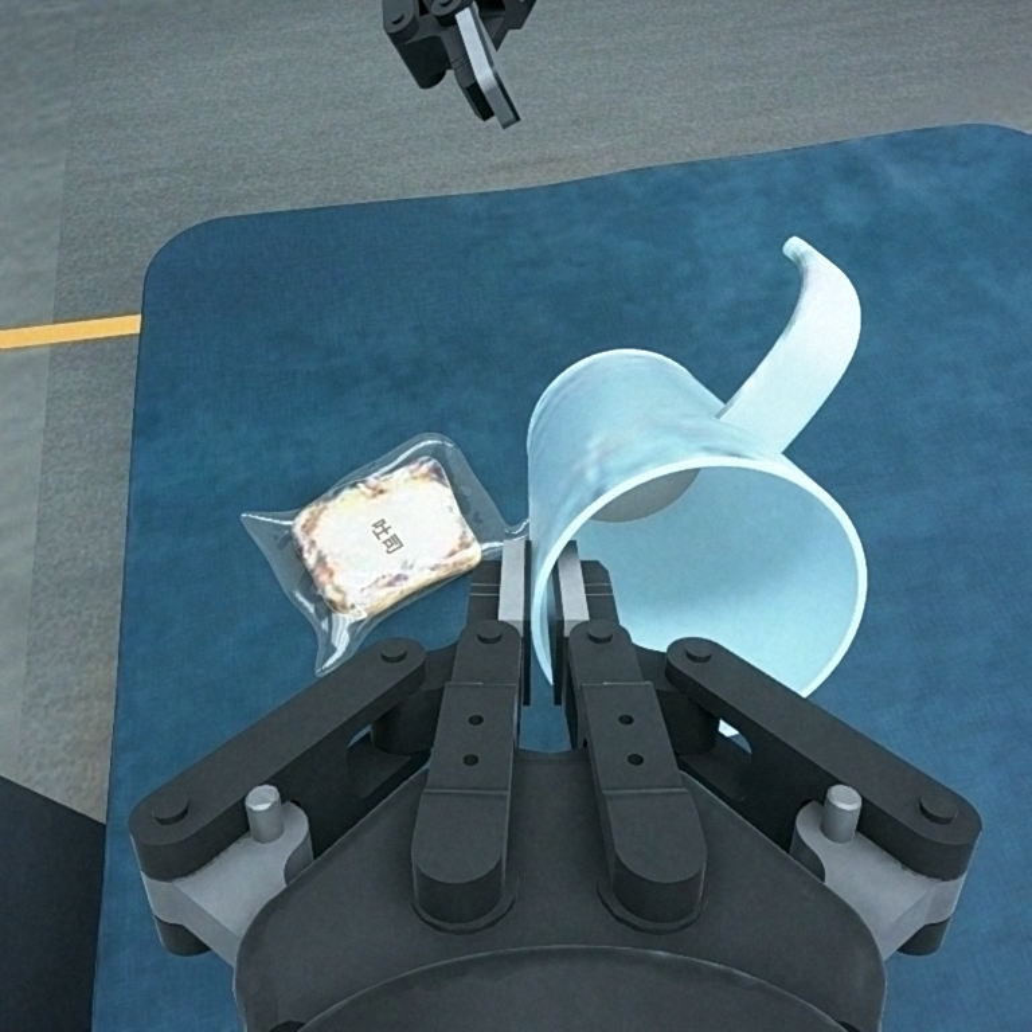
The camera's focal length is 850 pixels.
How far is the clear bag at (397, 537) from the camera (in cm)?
47.2
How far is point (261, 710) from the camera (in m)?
0.444
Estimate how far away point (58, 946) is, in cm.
51.1
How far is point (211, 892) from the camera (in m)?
0.122
